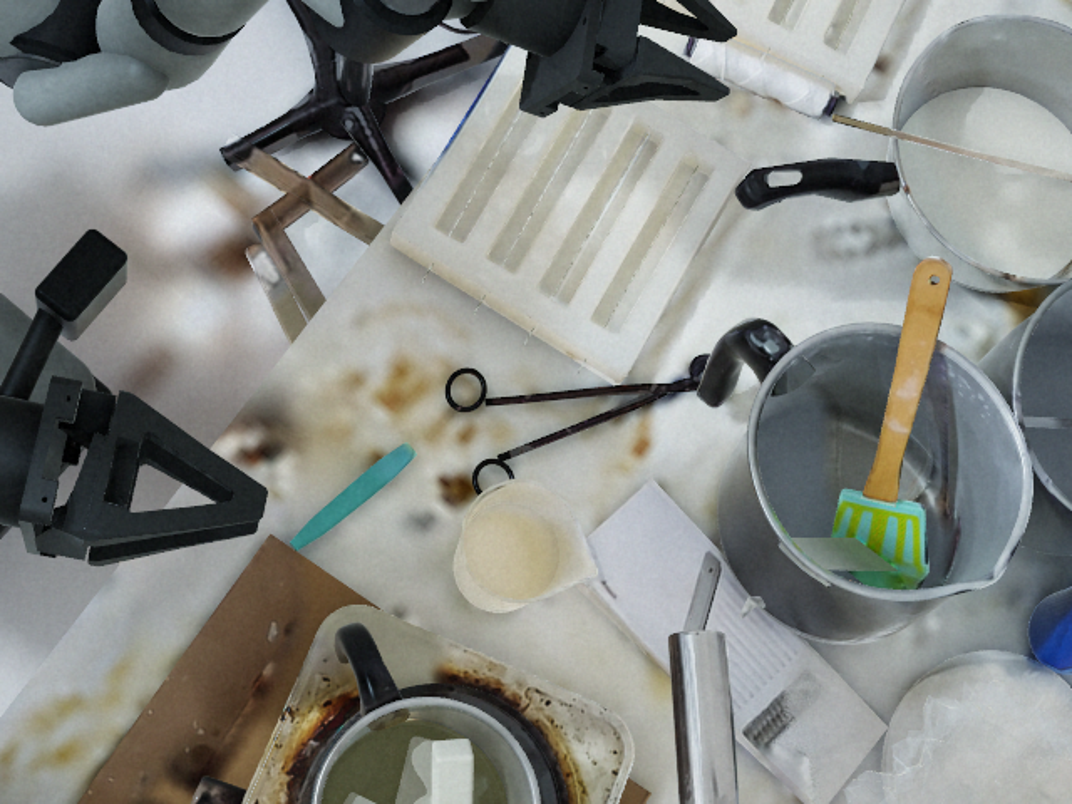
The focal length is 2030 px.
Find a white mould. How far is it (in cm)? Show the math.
Location: (580, 247)
Edges: (449, 141), (682, 281)
Apparent size = sqrt((682 - 449)^2 + (281 - 141)^2) = 272 px
True size: about 17.8 cm
Distance = focal length * true size / apparent size = 2030 * 17.8 / 272 = 132.8 cm
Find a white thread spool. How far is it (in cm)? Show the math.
Location: (801, 82)
Edges: (686, 42), (835, 106)
Apparent size = sqrt((835 - 686)^2 + (106 - 42)^2) = 162 px
True size: about 11.0 cm
Distance = focal length * true size / apparent size = 2030 * 11.0 / 162 = 137.8 cm
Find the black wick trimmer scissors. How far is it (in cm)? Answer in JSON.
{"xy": [689, 384], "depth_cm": 133.0}
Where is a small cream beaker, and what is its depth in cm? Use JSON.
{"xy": [531, 555], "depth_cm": 125.1}
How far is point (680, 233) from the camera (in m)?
1.34
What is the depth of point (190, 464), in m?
0.90
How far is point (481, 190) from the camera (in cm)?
134.2
